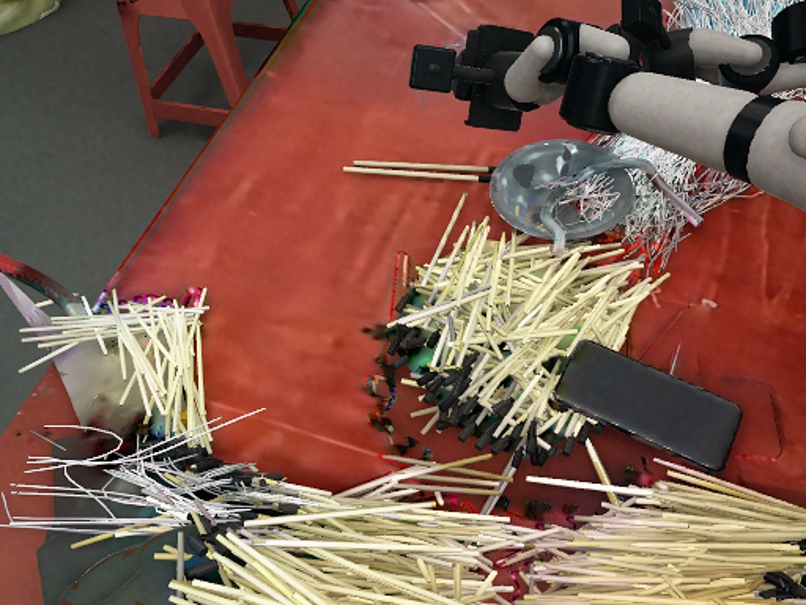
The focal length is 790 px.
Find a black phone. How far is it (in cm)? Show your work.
Location: (619, 388)
Opposite edges: (565, 367), (733, 442)
Size in the image = sqrt((733 - 565)**2 + (442 - 367)**2) = 184 px
Actual size ~ 17.2 cm
Distance from the camera = focal length * actual size / size in the image = 790 * 17.2 / 184 = 73.8 cm
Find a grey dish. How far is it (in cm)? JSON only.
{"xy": [543, 166], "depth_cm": 100.4}
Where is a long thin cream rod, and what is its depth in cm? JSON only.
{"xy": [410, 174], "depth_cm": 103.7}
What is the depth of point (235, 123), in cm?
115.7
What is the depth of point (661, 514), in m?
0.700
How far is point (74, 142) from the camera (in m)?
2.235
